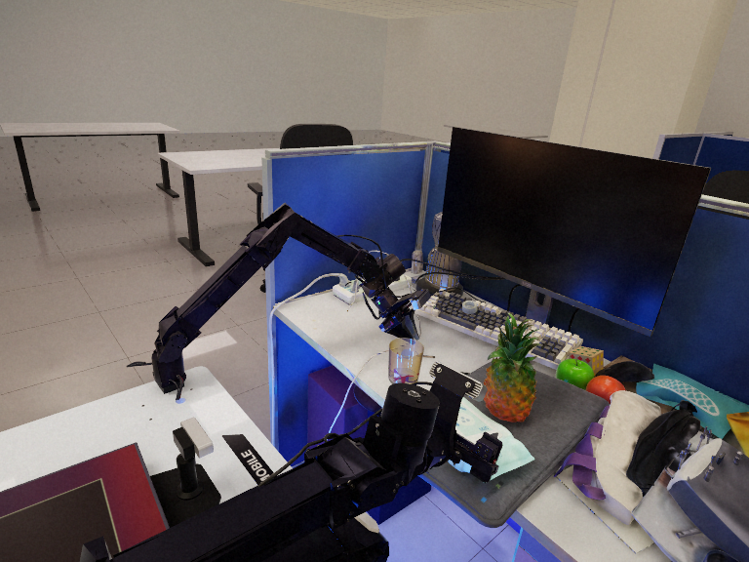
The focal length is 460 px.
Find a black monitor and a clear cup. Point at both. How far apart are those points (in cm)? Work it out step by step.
Black monitor: pixel (588, 239), depth ≈ 106.0 cm
Clear cup: pixel (399, 363), depth ≈ 102.8 cm
Difference across the image ≈ 51.5 cm
Depth difference = 106.0 − 102.8 = 3.2 cm
Straight-line distance = √(difference across the image² + depth difference²) = √(51.5² + 3.2²) = 51.6 cm
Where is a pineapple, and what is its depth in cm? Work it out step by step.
Position in the image: (510, 395)
Edge pixels: (507, 421), (516, 322)
Size in the image = √((516 − 507)² + (421 − 322)²) = 99 px
Real size ≈ 20.3 cm
Distance from the camera = focal length × real size ÷ size in the image = 460 × 20.3 ÷ 99 = 94.3 cm
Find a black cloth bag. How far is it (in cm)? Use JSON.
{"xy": [673, 433], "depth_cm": 88.1}
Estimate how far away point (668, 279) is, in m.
0.955
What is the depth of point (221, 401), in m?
0.973
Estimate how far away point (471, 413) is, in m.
0.892
